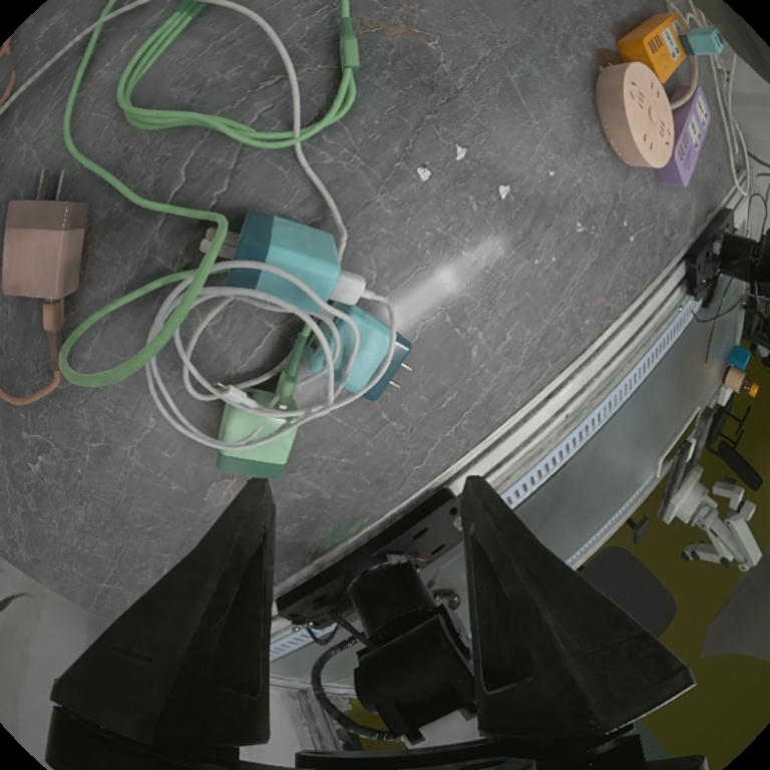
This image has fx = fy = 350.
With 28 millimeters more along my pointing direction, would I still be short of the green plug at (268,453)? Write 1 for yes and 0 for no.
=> 1
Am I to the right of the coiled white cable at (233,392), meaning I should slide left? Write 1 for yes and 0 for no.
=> 1
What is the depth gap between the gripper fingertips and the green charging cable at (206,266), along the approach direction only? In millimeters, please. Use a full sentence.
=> The along-axis distance from the fingertips to the green charging cable at (206,266) works out to 37 millimeters.
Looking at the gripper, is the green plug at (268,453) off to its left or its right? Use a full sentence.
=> To bring the tool in line with the green plug at (268,453), nudge it left.
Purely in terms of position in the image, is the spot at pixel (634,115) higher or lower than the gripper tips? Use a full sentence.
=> The spot at pixel (634,115) is higher in the image.
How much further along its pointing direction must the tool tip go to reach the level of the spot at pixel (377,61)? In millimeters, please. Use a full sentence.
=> Along the gripper's pointing direction, the spot at pixel (377,61) lies ahead of the fingertips by 150 millimeters.
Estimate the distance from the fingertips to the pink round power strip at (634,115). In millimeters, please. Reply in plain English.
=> Distance from the fingertips to the pink round power strip at (634,115): 327 millimeters.
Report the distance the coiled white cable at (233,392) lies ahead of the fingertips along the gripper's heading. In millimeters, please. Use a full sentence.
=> The coiled white cable at (233,392) lies ahead of the gripper tips, along the gripper axis, by 66 millimeters.
